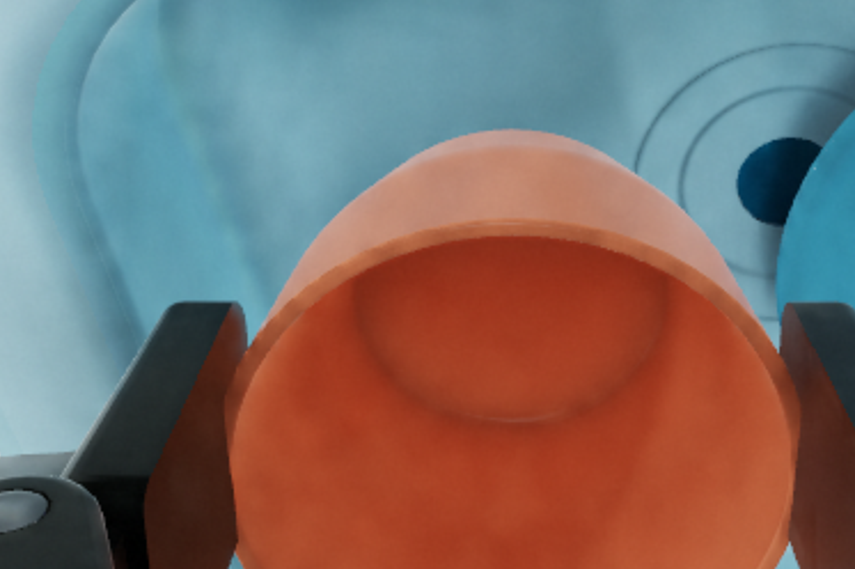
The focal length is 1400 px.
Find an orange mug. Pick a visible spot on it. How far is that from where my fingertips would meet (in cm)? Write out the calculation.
Where the fingertips would meet: pixel (510, 372), depth ~ 14.2 cm
Orange mug: pixel (615, 489), depth ~ 16.0 cm
Forward = object depth - fingertip depth = 16.0 - 14.2 = 1.8 cm
Right of the fingertips ~ 1.2 cm
Down from the fingertips ~ 1.6 cm
Distance = sqrt(forward**2 + right**2 + down**2) = sqrt(1.8**2 + 1.2**2 + 1.6**2) = 2.7 cm
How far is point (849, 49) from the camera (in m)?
0.241
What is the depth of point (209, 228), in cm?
23.8
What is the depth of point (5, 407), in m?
0.204
